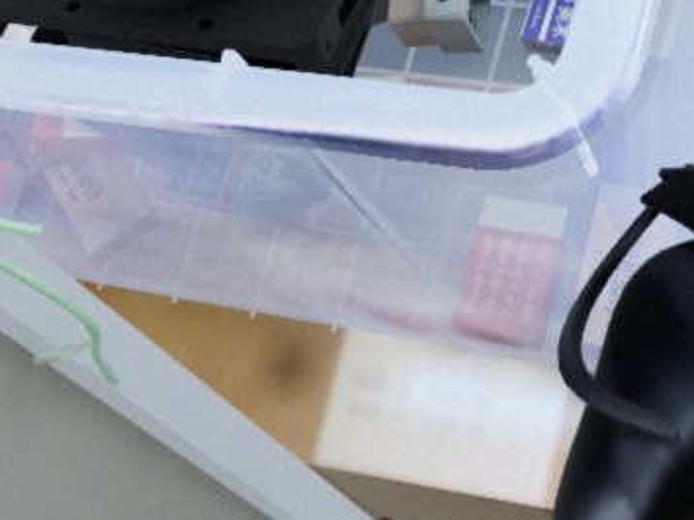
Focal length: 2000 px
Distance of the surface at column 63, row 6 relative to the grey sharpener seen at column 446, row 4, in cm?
15.3 cm.
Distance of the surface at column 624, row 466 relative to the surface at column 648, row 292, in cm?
3.2 cm.
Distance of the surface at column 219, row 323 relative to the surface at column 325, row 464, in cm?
6.3 cm.
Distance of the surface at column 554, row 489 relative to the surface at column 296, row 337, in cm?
10.0 cm.
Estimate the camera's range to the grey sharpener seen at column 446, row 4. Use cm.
64.5 cm.
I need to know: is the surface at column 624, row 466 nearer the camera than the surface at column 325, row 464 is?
Yes.
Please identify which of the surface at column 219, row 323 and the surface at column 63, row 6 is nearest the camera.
The surface at column 63, row 6.
